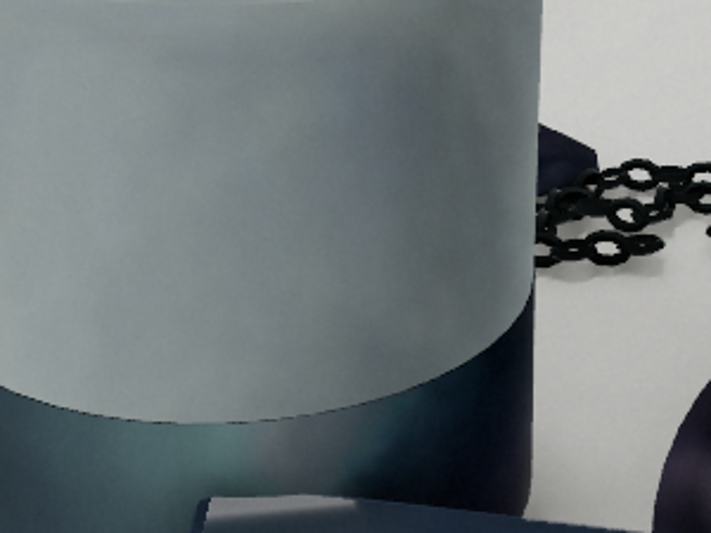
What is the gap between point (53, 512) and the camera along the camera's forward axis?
8.14 inches

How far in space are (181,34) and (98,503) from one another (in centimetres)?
6.4

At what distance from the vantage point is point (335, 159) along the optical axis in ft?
0.596

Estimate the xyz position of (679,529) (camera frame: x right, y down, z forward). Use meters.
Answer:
(0.045, 0.036, 0.211)

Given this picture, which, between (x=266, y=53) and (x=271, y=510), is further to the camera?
(x=271, y=510)

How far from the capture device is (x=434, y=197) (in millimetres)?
191

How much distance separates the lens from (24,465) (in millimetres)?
206

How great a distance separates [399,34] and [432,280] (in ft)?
0.110

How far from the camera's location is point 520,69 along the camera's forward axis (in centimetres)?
19.8

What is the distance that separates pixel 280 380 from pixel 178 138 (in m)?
0.034

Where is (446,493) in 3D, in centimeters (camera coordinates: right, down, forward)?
(1.2, 3.1, 21.2)

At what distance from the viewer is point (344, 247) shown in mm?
187

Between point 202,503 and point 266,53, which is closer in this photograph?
point 266,53

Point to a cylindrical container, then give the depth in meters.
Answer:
(107,126), 0.179 meters

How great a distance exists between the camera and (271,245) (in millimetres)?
184

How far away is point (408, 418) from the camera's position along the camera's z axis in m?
0.202

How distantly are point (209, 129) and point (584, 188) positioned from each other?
0.176 m
